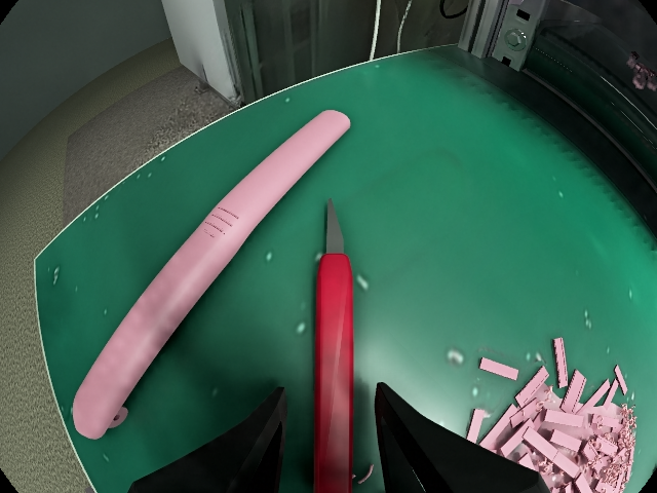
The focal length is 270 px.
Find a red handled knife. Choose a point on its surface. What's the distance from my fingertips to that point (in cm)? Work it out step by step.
Where the fingertips would meet: pixel (330, 397), depth: about 10.1 cm
Red handled knife: pixel (334, 265), depth: about 13.4 cm
Forward = object depth - fingertip depth = 13.4 - 10.1 = 3.3 cm
Right of the fingertips: about 0.2 cm
Down from the fingertips: about -5.3 cm
Distance = sqrt(forward^2 + right^2 + down^2) = sqrt(3.3^2 + 0.2^2 + (-5.3)^2) = 6.2 cm
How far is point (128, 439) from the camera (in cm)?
9.2
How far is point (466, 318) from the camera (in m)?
0.128
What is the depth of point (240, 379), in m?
0.114
